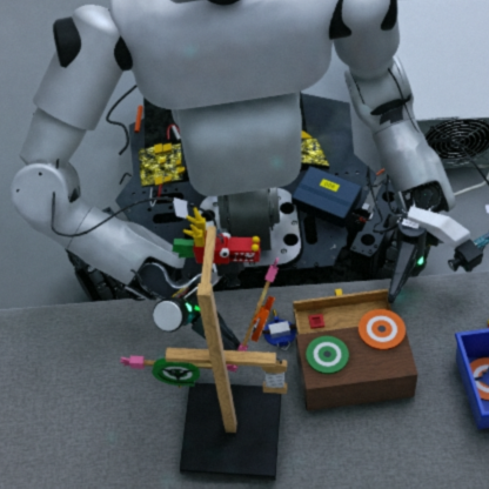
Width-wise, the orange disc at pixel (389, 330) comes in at 6 centimeters.
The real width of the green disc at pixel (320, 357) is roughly 6 centimeters.
